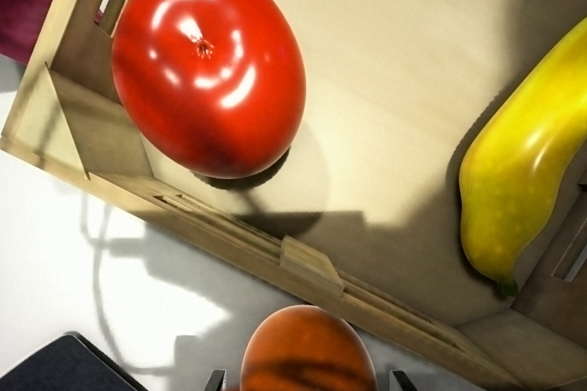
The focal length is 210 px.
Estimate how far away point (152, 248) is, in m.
0.149
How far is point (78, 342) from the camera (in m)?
0.148
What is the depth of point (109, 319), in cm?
15.4
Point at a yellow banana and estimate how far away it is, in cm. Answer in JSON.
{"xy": [494, 173], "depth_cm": 11.2}
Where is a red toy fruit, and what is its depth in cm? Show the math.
Position in the image: (178, 51)
Opposite edges: (114, 84), (305, 84)
Size in the image = 305 − 114 = 191 px
Real size ≈ 6.3 cm
Depth = focal length × real size / size in the image = 210 × 6.3 / 191 = 6.9 cm
